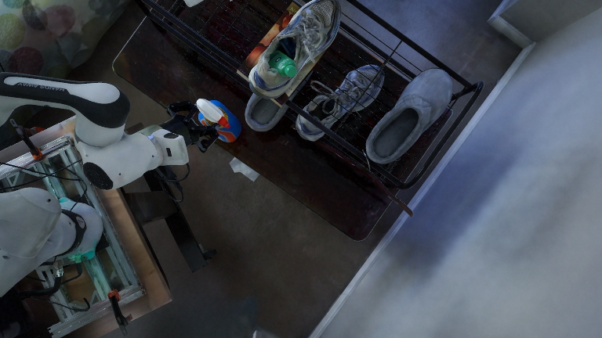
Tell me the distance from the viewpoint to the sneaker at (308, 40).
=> 1.02 m
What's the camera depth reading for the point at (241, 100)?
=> 1.44 m
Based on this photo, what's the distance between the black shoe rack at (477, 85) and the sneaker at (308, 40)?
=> 0.40 m
